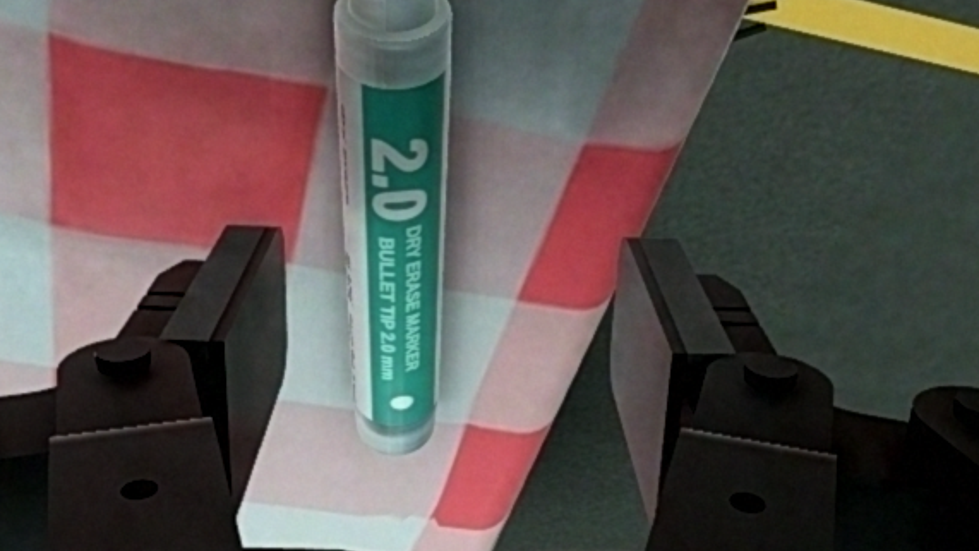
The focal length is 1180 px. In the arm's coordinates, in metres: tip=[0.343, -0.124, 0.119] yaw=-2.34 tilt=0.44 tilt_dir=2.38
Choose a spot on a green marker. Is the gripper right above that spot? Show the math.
Green marker: at (403, 110)
Where the gripper would land: (456, 100)
Gap right in the picture ≈ -0.007 m
Gap up in the picture ≈ 0.010 m
Picture right, in the arm's axes = (cos(yaw), sin(yaw)) = (cos(-2.34), sin(-2.34)) = (-0.696, -0.718)
Picture up, in the arm's axes = (-sin(yaw), cos(yaw)) = (0.718, -0.696)
Move = gap right · picture right + gap up · picture up = -0.007 · (-0.696, -0.718) + 0.010 · (0.718, -0.696) = (0.012, -0.002) m
Target = tip + move = (0.343, -0.124) + (0.012, -0.002) = (0.355, -0.126) m
Length of the move = √(0.012² + (-0.002)²) = 0.012 m
Lined up (within 0.02 m)? 0.012 < 0.02, so yes
